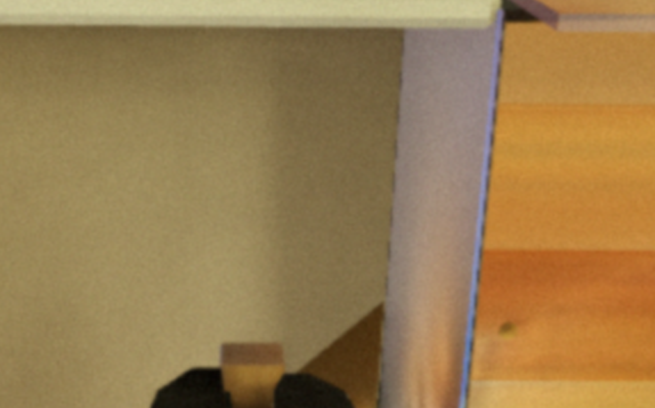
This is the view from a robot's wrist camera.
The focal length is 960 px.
the spot at pixel (521, 361) depth	8.3 inches.
3D dist the spot at pixel (546, 99) to the spot at pixel (546, 112)	0.1 inches.
the spot at pixel (546, 112) camera depth	7.5 inches.
viewer distance to the spot at pixel (192, 19)	7.0 inches.
